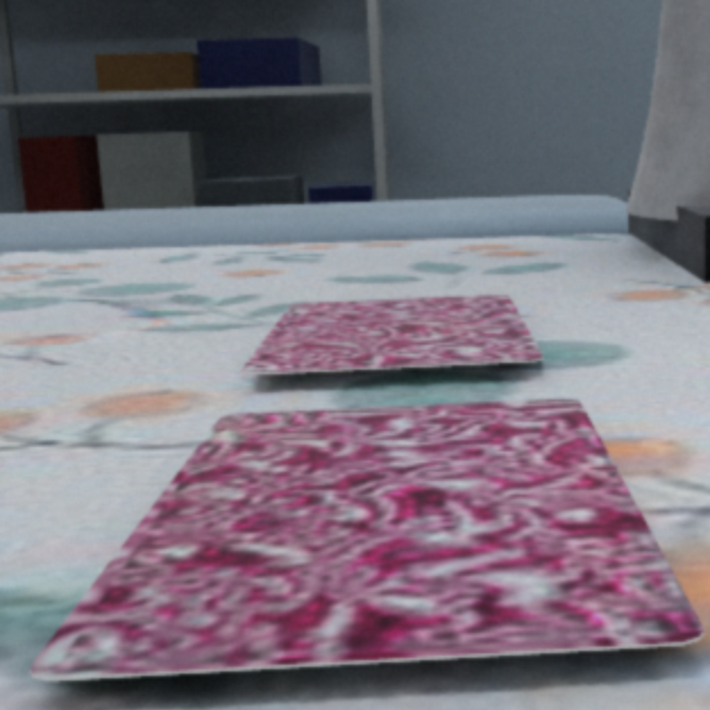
<question>What's the straight distance from the surface at 330,597 over to the pink patterned playing card at 339,348?
A: 0.077 m
B: 0.124 m</question>
<answer>B</answer>
<question>How far is the surface at 677,516 from the surface at 14,320?
A: 0.077 m
B: 0.132 m
C: 0.228 m</question>
<answer>C</answer>
<question>the camera and the pink patterned playing card at 339,348 less than 0.12 m apart?
A: No
B: Yes</question>
<answer>A</answer>
<question>How far back from the lens is the surface at 595,341?
A: 0.238 m
B: 0.150 m</question>
<answer>A</answer>
<question>Which is farther away in this picture, the surface at 677,516 or the surface at 330,597?
A: the surface at 677,516
B: the surface at 330,597</question>
<answer>A</answer>
<question>How far does the camera sit from the surface at 200,364?
A: 0.111 m
B: 0.163 m
C: 0.239 m
D: 0.350 m</question>
<answer>C</answer>
